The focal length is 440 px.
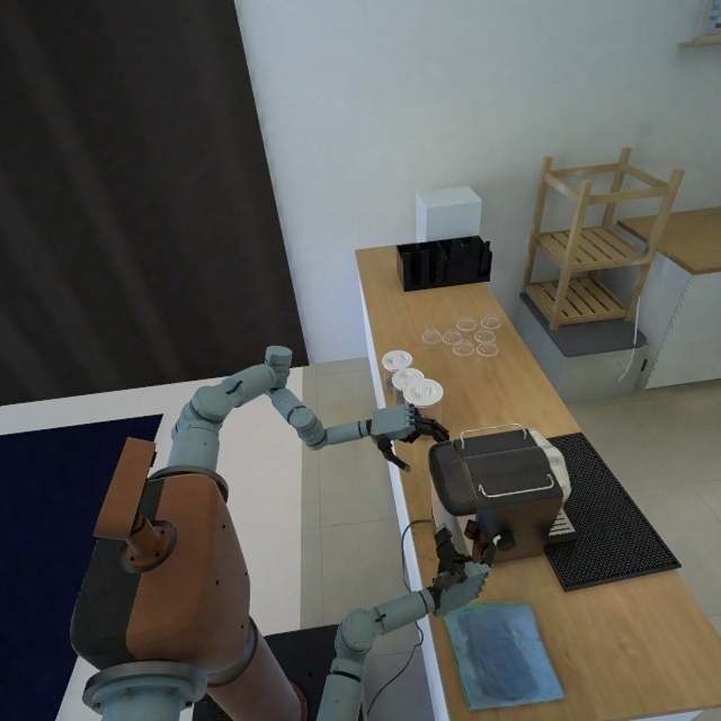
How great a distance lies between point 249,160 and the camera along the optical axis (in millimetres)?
2273

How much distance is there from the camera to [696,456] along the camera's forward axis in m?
2.268

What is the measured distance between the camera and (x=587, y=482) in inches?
50.02

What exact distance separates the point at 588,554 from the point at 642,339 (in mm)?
1722

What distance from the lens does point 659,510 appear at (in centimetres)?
205.8

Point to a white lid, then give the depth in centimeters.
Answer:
[427, 391], 139.3 centimeters

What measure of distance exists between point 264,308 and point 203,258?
46.3 centimetres

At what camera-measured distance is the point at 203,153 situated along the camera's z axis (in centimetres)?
223.3

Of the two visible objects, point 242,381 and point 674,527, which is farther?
point 674,527

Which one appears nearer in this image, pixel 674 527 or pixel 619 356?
pixel 674 527

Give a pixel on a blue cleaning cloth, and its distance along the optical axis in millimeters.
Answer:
(510, 652), 962 millimeters

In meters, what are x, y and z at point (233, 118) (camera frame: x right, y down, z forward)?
(-0.614, -1.171, 2.152)

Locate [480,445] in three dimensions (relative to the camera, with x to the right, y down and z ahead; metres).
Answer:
(0.286, 0.203, 1.058)

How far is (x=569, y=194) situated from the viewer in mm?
2187

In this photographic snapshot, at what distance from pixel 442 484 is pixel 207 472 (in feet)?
1.633

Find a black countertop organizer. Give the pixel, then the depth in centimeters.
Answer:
(426, 257), 209.8 centimeters

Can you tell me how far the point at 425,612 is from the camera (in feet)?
2.700

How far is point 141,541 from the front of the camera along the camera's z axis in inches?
26.94

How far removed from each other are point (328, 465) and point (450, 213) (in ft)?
4.829

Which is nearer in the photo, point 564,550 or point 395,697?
point 564,550
